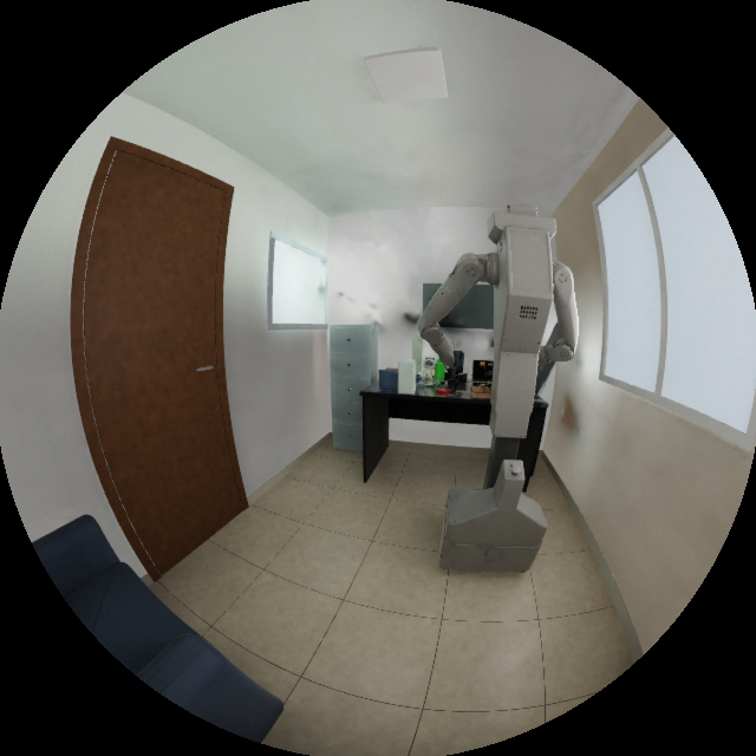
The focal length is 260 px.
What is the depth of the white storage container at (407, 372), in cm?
170.9
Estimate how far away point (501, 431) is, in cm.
109.4
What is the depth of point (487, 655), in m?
0.56
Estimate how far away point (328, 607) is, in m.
0.86
